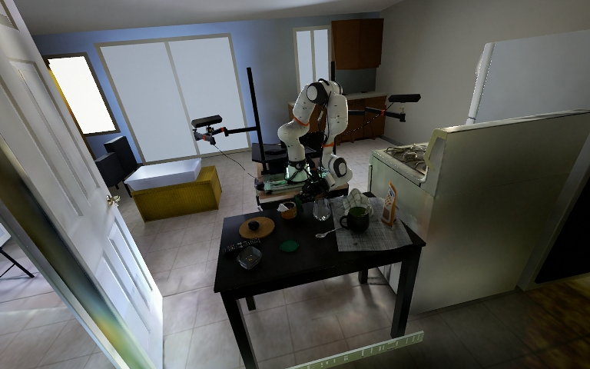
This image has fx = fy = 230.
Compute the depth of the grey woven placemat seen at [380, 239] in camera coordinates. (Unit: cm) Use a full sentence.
Relative to the camera, the grey woven placemat seen at [380, 239] sits at a depth of 103.7 cm.

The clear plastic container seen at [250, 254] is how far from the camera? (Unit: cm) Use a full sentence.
The distance from the camera to the clear plastic container seen at [250, 254] comes out to 102.7 cm.

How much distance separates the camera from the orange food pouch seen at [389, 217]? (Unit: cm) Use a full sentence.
From the lens, the orange food pouch seen at [389, 217] is about 109.2 cm away.

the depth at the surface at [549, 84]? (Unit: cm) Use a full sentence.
In this image, the depth of the surface at [549, 84] is roughly 122.2 cm.

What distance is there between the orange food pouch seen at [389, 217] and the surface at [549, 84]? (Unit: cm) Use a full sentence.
The actual distance between the orange food pouch seen at [389, 217] and the surface at [549, 84] is close to 114.3 cm.

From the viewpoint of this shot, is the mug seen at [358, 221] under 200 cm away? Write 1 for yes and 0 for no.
1

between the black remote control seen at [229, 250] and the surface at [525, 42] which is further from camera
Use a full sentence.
Of the black remote control seen at [229, 250] and the surface at [525, 42], the one with the larger depth is the surface at [525, 42].

